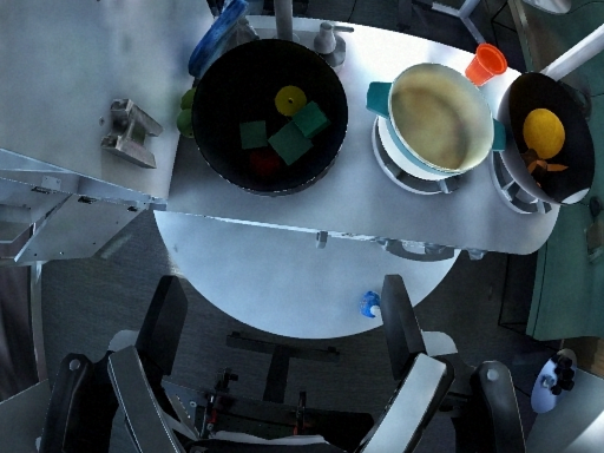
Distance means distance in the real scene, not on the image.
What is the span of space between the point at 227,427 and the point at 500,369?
2.438 feet

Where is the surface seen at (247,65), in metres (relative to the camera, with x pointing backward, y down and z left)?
(-0.313, -0.192, 0.066)

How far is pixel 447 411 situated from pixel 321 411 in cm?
68.5

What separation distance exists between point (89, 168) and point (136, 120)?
0.06m

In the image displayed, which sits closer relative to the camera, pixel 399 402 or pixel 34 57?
pixel 399 402

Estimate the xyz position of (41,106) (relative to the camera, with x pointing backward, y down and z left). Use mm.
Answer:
(-124, -76, 165)

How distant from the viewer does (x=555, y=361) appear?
1154 mm

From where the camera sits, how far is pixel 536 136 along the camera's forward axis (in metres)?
0.28

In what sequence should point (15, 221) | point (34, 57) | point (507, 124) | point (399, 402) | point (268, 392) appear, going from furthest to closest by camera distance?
point (268, 392) > point (15, 221) > point (507, 124) > point (34, 57) > point (399, 402)

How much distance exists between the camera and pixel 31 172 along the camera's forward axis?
30.9 centimetres

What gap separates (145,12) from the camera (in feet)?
0.66

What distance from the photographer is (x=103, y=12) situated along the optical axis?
148mm

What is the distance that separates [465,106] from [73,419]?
1.339 ft

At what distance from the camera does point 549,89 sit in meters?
0.27

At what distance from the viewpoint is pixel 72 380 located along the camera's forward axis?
0.07 m

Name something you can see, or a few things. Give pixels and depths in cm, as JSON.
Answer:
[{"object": "dark green block", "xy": [287, 148], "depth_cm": 34.0}, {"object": "dark red round toy", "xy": [268, 159], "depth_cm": 34.8}, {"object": "yellow ball toy", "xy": [547, 138], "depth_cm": 26.5}, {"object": "cream pot", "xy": [428, 116], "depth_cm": 31.6}, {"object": "orange container", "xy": [496, 61], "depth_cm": 30.9}]

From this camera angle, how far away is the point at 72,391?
0.209ft

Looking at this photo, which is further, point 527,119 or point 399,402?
point 527,119
